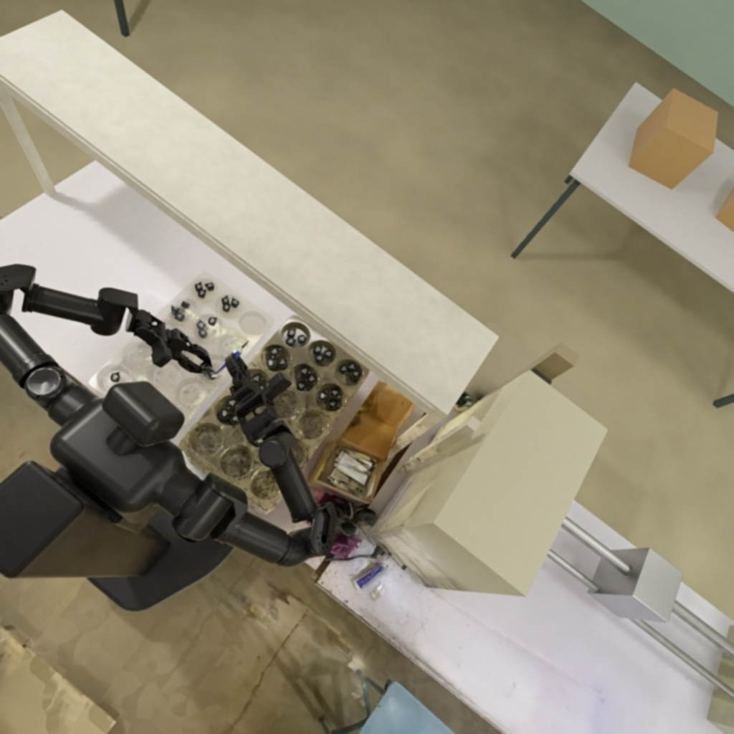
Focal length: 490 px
what depth is the surface at 405,284 at
(in m) Leave out the unit. 1.46
Could you figure out which of the brown cardboard box seen at 378,426 and the beige machine seen at 486,530 is farther away? brown cardboard box
Estimate the distance that separates the blue metal chair seen at 406,716 and the brown cardboard box seen at 378,426. (in m) Leave out the unit. 1.07
How far off is the surface at 101,137 from whoever took this picture? (in m) Leave out the unit. 1.41
